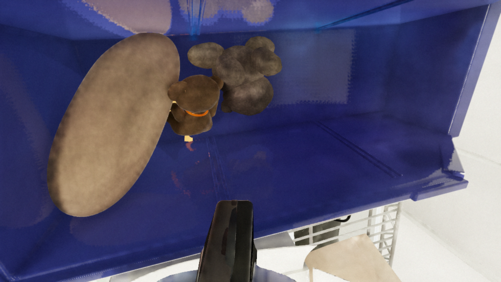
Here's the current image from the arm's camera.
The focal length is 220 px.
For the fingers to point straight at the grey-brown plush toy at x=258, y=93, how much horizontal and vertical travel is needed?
Right by 1.2 centimetres, up by 3.5 centimetres
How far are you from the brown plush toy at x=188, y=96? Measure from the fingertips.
10.6 centimetres
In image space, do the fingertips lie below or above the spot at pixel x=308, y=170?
Below
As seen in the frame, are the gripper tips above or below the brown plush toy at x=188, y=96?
Below
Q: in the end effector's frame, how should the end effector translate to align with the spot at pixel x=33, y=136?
Left by 11.7 centimetres, up by 1.7 centimetres
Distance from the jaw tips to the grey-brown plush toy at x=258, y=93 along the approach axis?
12.1 centimetres
